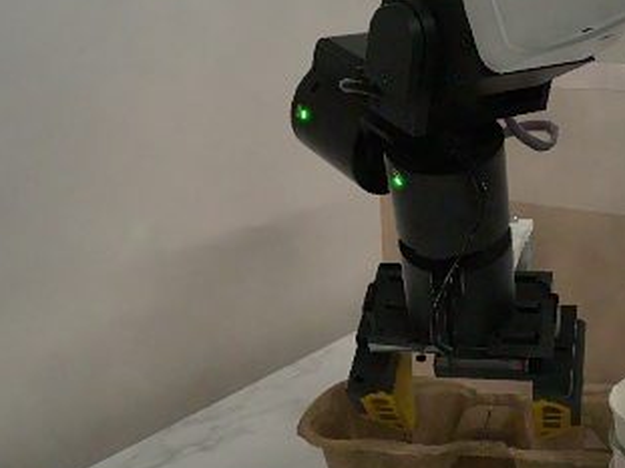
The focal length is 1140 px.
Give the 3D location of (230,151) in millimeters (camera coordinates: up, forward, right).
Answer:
(69, 964, -68)

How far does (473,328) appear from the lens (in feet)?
1.872

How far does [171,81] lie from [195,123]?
0.042 m

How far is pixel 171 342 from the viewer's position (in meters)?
0.934

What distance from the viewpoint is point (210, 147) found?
37.22 inches

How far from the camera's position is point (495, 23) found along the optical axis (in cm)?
45.2

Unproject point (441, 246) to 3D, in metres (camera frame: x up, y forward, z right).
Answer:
(-0.006, 0.538, 0.061)

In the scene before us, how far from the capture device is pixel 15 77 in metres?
0.793

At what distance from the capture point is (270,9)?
3.233 feet

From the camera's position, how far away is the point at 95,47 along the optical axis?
84.4cm

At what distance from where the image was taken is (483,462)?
0.703 metres

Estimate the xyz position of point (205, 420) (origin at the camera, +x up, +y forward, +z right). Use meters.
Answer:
(-0.147, 0.901, -0.084)

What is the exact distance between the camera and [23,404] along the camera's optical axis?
0.825 meters

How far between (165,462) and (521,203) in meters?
0.324

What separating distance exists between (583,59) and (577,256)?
0.736 ft

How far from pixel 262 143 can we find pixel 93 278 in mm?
210

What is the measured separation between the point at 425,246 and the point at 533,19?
0.139 m
